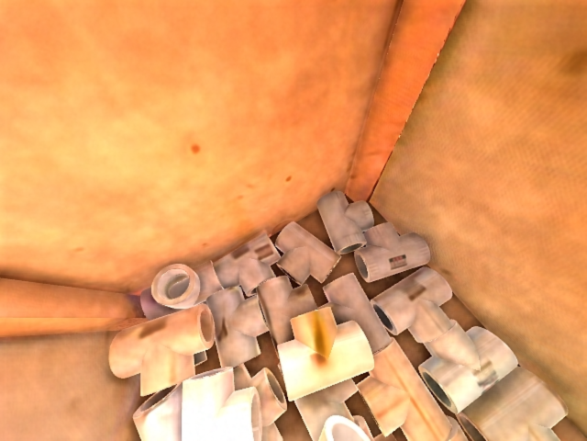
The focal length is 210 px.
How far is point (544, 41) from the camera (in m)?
0.08
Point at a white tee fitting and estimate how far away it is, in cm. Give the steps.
Position in the image: (339, 359)
Edges: (280, 363), (363, 332)
Size in pixels = √((363 − 280)² + (363 − 332)²) = 89 px
Real size ≈ 6.1 cm
Depth = focal length × real size / size in pixels = 210 × 6.1 / 89 = 14.4 cm
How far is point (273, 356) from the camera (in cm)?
19.7
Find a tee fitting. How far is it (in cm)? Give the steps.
Position in the image: (294, 259)
Edges: (277, 238), (328, 276)
Size in pixels = √((328 − 277)² + (276 − 238)²) = 64 px
Real size ≈ 6.2 cm
Depth = focal length × real size / size in pixels = 210 × 6.2 / 64 = 20.3 cm
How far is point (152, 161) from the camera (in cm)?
10.2
